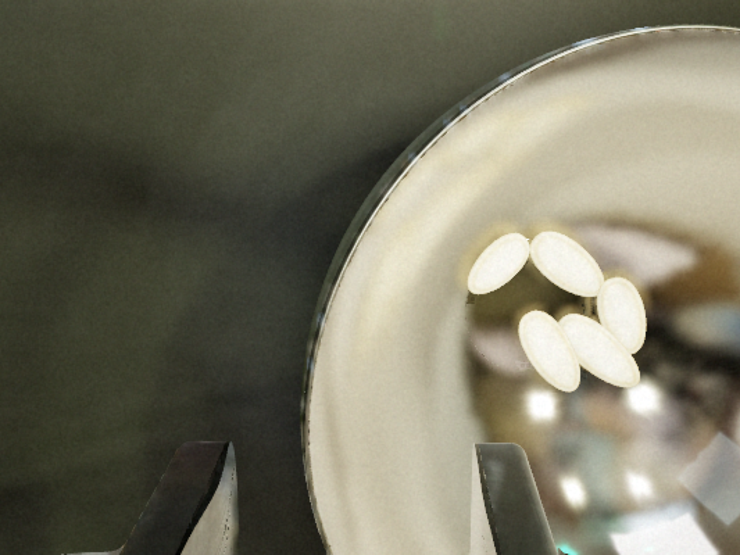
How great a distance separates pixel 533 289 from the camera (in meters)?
0.23

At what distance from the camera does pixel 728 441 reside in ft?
0.74

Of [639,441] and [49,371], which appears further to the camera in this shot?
[639,441]

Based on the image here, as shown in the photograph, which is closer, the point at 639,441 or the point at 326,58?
the point at 326,58

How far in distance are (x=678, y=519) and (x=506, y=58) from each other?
10.4 cm

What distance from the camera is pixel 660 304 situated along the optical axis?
0.23 meters

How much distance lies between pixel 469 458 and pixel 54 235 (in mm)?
97

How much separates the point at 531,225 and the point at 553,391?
3.9 cm

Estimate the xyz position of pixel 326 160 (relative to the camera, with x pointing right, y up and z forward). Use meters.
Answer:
(-0.009, 0.024, 0.212)

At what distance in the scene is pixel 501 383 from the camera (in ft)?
0.76

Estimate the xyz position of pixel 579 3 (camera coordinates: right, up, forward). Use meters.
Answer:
(0.044, 0.057, 0.217)

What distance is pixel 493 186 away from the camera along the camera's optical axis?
8.38 inches

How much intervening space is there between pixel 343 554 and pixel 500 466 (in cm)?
5.8

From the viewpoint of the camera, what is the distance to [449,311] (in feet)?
0.73

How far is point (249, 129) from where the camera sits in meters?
0.21

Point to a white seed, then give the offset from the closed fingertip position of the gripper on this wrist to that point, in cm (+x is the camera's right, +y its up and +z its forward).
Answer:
(553,365), offset (4.3, 1.2, 8.8)

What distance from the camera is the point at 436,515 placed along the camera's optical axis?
0.697 feet
